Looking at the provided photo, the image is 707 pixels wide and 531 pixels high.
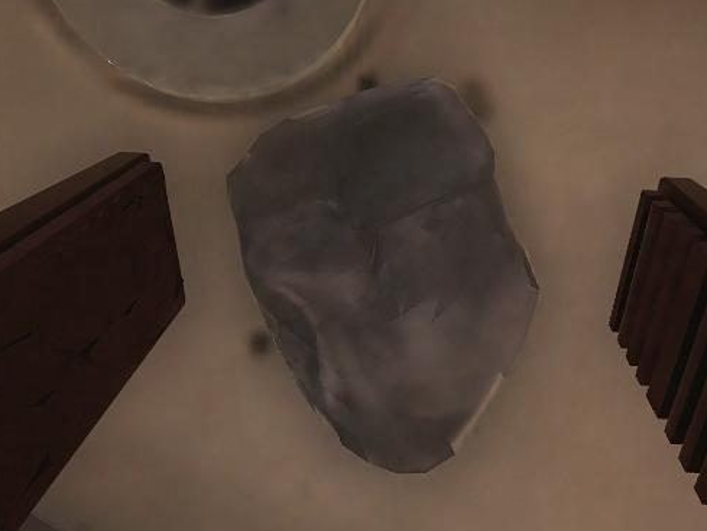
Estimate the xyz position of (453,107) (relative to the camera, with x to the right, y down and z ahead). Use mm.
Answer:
(14, -22, 80)

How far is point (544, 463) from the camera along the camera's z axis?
9.9 cm

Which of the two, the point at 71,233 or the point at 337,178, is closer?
the point at 71,233

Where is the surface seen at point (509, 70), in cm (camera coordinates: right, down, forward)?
(2.7, -3.3, 9.7)

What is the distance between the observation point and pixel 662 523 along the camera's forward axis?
0.100 metres

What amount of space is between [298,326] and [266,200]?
0.020 meters

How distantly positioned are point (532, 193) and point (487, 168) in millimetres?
25

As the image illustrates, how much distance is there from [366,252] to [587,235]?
4.9 cm

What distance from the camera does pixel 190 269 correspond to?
97 mm

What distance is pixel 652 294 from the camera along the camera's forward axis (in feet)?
0.211

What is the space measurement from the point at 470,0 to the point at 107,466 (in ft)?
0.319

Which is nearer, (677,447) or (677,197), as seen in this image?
(677,197)

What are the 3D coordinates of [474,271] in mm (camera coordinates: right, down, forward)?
(17, 1, 78)

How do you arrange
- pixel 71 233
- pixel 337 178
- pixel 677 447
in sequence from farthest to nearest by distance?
1. pixel 677 447
2. pixel 337 178
3. pixel 71 233

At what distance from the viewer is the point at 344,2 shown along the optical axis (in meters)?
0.089

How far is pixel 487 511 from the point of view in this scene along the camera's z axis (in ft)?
0.325

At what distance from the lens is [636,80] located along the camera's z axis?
0.098 meters

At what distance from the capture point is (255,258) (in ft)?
0.246

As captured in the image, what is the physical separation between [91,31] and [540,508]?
10.6 cm

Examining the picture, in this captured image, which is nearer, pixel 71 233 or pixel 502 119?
pixel 71 233

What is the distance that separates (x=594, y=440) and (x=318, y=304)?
2.33 inches

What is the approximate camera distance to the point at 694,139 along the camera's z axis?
0.323 ft

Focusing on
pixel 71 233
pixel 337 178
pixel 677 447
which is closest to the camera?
pixel 71 233
